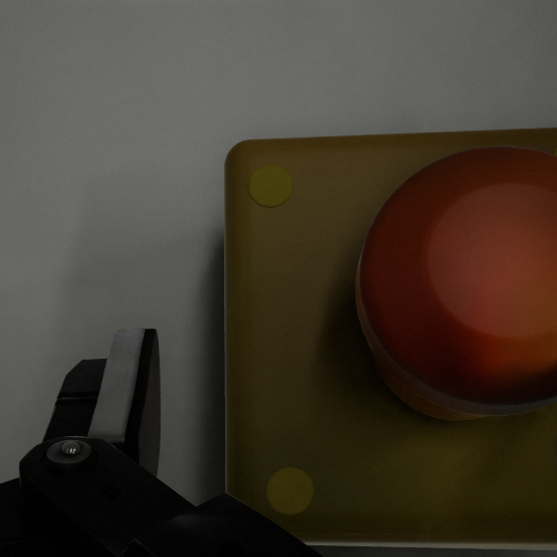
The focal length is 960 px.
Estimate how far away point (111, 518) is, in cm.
10.3
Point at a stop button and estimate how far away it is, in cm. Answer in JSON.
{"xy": [370, 314], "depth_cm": 13.6}
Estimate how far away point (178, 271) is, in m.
0.22
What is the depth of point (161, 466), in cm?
21.5
